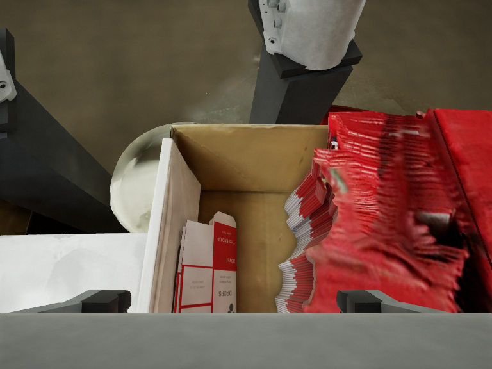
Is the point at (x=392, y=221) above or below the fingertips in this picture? above
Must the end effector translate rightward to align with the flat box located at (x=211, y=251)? no
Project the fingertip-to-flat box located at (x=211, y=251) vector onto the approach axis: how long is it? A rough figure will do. 0.22 meters
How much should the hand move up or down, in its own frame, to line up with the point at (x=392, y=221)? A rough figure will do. 0.03 meters up
